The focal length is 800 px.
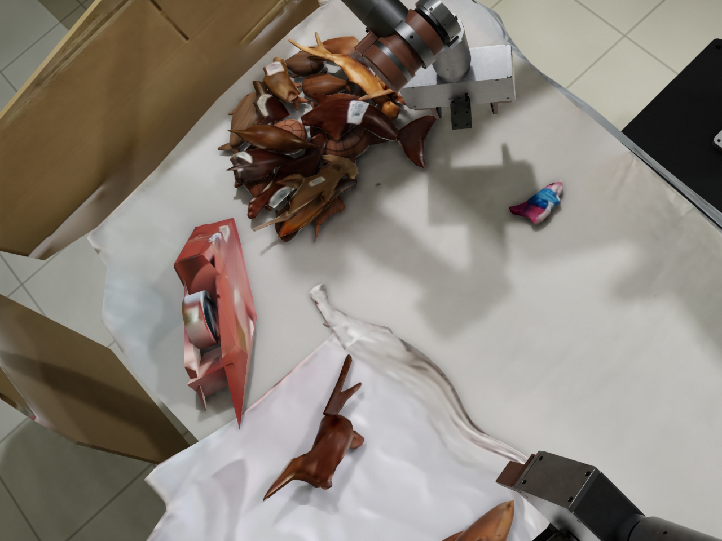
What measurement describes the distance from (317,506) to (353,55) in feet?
2.31

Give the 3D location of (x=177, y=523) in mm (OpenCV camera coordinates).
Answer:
(-253, 350, 1107)

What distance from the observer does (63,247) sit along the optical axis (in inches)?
56.48

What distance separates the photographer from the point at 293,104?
129.7cm

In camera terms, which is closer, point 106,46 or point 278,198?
point 106,46

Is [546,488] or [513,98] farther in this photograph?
[513,98]

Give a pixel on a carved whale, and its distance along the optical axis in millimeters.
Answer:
(338, 106), 1226 millimeters

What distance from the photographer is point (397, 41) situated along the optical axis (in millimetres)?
852

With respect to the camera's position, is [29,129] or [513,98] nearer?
[513,98]

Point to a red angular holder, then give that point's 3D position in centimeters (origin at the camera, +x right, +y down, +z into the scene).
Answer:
(198, 263), at (-23.8, -1.0, 117.2)

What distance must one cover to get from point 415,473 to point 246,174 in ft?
1.68

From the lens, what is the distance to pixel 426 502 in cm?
103.5

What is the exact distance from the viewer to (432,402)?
1088 mm

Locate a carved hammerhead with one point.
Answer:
(335, 168)

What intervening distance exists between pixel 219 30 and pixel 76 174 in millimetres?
331

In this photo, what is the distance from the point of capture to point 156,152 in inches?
56.73

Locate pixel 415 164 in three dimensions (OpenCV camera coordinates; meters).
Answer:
(0.083, -0.162, 1.219)

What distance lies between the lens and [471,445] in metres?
1.06

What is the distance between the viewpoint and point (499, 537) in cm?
96.1

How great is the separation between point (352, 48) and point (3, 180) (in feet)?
1.88
